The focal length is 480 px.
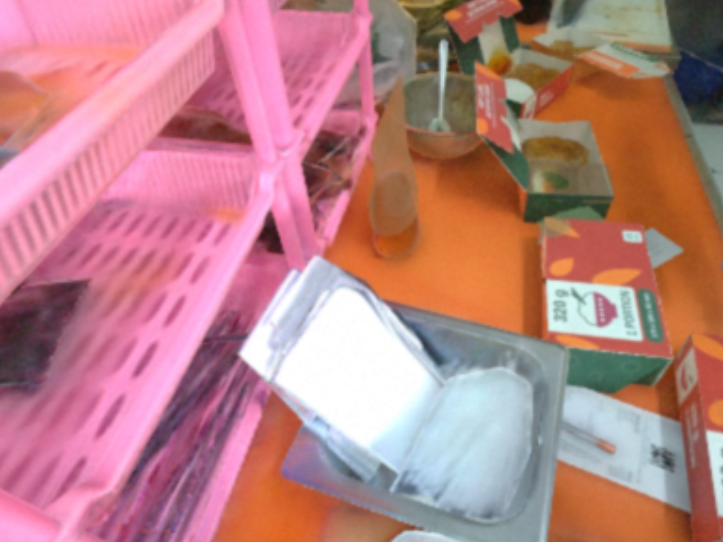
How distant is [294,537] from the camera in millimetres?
389

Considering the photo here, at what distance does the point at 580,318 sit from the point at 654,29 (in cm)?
86.1

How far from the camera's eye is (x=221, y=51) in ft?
1.968

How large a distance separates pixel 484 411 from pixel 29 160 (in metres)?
0.311

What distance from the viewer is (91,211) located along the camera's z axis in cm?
43.5

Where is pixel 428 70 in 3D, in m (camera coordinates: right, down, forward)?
(0.118, -0.348, 0.828)

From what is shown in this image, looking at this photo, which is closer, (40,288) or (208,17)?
(208,17)

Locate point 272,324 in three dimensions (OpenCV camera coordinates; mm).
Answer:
(-58, 36, 329)

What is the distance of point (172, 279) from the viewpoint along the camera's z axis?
1.258 feet

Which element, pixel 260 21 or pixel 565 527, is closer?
pixel 260 21

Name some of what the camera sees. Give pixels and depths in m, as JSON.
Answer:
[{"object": "white flat pack", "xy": [337, 352], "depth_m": 0.331}]

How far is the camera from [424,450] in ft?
1.178

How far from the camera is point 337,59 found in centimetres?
62.2

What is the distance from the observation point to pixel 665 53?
90.8 cm

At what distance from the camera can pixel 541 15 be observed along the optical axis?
1012 millimetres

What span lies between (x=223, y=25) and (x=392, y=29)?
0.464m

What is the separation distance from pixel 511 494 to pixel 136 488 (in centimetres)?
30.2

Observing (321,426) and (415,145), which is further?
(415,145)
